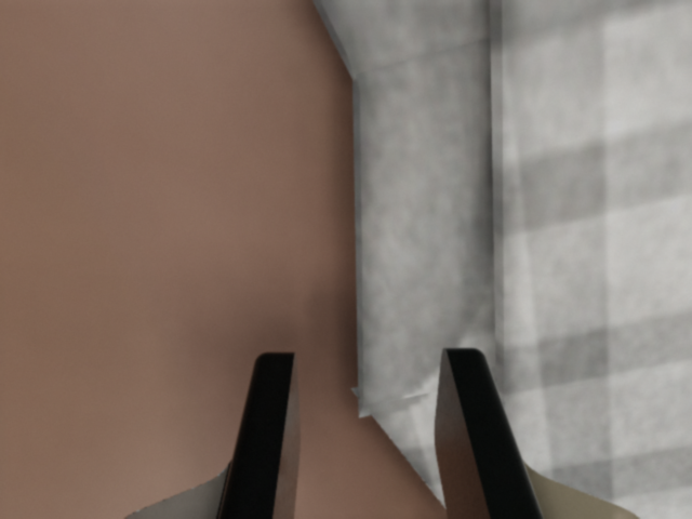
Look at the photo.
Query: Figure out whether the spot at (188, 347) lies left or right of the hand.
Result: left
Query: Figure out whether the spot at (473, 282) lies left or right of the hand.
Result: right
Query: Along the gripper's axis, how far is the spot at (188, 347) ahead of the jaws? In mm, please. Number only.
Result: 28
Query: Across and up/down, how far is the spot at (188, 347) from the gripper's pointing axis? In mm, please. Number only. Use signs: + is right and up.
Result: [-39, -12]
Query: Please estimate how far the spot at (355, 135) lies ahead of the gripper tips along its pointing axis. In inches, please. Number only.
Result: 0.9
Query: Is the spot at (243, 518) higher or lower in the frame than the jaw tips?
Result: lower
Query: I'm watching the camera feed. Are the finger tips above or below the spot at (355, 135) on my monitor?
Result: below
